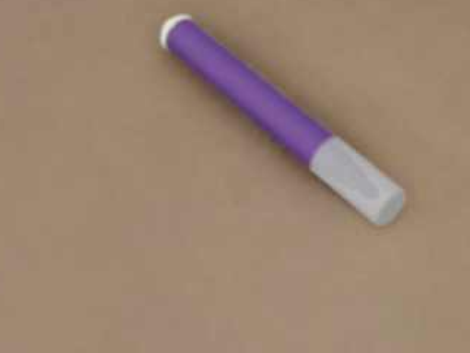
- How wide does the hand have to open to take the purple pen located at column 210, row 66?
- 1.6 centimetres
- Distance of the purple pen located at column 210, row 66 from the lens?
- 40.7 centimetres
